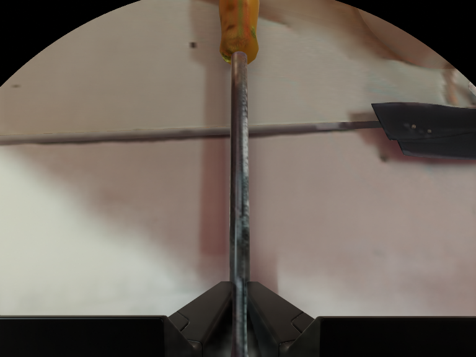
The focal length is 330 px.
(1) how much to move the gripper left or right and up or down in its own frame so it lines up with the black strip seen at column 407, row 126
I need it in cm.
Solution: 7.7 cm right, 6.0 cm up
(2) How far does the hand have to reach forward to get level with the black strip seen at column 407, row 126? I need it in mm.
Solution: 44 mm
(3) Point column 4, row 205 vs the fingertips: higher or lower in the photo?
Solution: higher
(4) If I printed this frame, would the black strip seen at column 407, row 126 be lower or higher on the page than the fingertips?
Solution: higher
